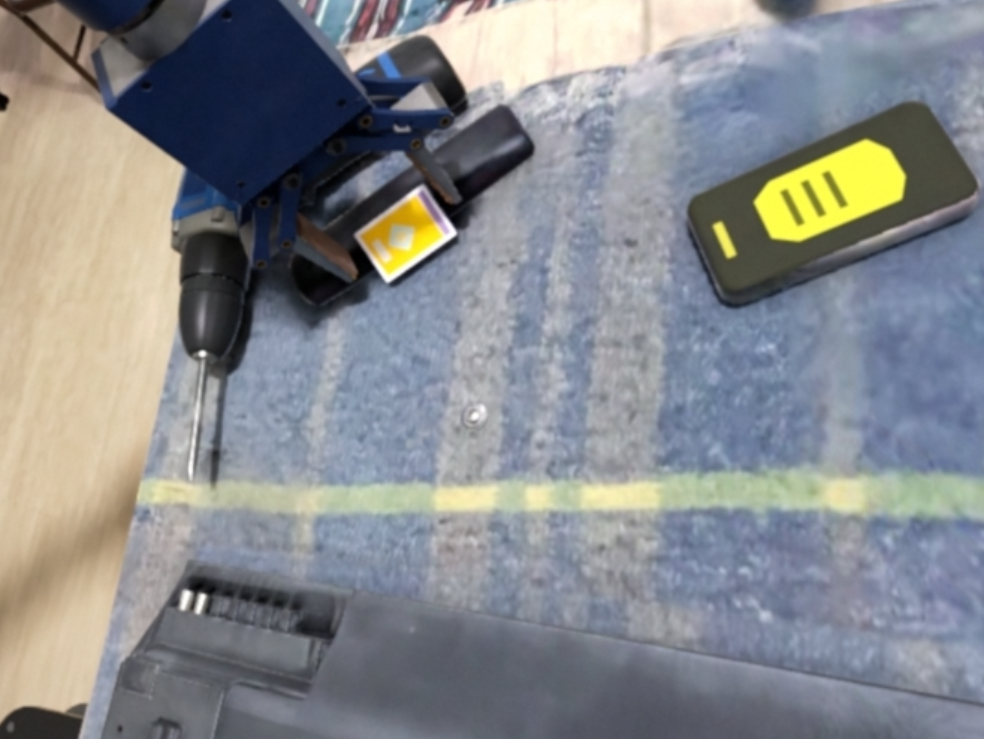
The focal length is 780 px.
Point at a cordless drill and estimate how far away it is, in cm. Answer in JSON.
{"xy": [223, 252], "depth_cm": 50.8}
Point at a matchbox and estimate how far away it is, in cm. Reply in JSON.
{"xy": [410, 223], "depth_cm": 47.3}
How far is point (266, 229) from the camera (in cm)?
40.4
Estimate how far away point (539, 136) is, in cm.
48.0
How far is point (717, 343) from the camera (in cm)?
39.1
